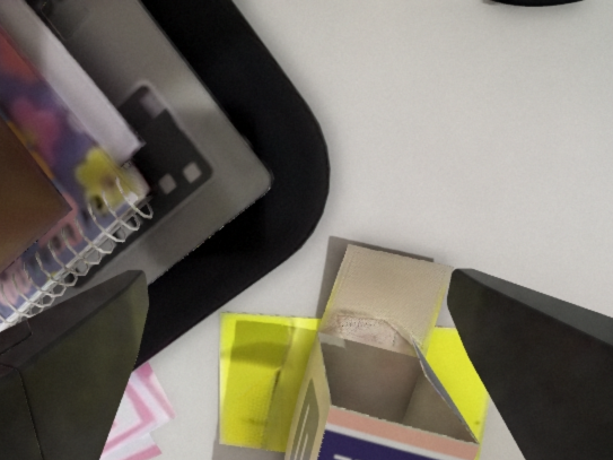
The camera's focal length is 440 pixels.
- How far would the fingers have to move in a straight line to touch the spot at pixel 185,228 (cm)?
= 8.6
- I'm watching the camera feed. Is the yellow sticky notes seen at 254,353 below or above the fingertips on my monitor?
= below
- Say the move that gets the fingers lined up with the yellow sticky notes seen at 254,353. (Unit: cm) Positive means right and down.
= [-1.0, +8.2]
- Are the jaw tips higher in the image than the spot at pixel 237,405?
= yes
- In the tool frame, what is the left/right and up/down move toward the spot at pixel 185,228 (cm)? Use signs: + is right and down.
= [-3.9, +1.3]
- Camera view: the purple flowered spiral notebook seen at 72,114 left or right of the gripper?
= left
